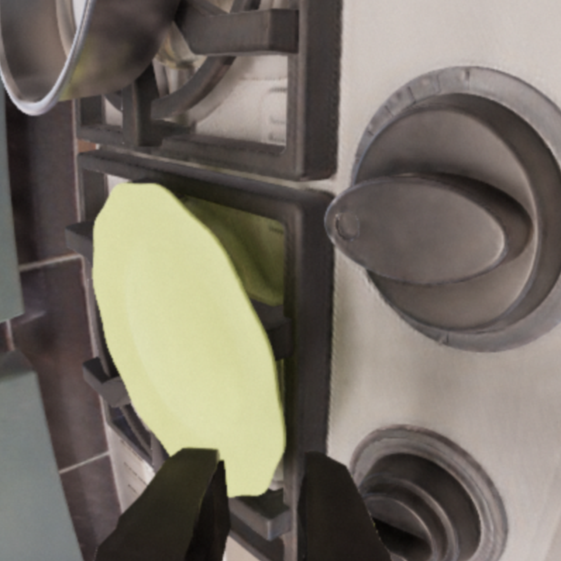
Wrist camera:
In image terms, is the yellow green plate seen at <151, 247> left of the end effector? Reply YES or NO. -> YES
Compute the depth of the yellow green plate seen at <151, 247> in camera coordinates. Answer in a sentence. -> The yellow green plate seen at <151, 247> lies at roughly 155mm from the camera.
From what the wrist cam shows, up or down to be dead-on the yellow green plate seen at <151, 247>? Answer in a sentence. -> To point right at the yellow green plate seen at <151, 247>, the image-frame shift for the gripper is up.
